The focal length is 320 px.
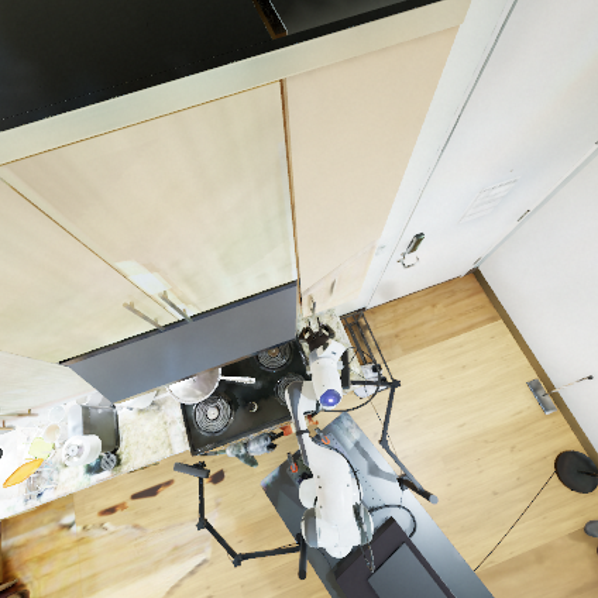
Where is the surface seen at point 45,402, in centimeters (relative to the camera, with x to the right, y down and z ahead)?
(-96.8, 39.4, 119.4)

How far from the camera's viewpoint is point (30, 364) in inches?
34.54

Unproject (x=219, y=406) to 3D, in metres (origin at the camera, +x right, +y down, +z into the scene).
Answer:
(-0.443, 0.591, 1.755)

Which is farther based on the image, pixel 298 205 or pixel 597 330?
pixel 597 330

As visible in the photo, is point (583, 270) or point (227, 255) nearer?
point (227, 255)

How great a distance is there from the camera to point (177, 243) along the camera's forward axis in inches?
25.20

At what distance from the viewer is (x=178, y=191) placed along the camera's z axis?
1.719 feet

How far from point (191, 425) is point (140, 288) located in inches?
49.26

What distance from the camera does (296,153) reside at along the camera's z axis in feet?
1.808

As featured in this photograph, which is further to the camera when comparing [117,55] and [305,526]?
[305,526]

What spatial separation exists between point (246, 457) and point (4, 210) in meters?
1.678

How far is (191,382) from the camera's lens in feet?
5.747

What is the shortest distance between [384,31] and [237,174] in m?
0.277

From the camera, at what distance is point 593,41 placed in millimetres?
1007

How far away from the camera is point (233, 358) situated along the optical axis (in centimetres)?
106.5

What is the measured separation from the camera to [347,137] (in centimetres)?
56.2

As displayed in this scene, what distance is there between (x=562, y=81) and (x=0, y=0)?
1.496 meters
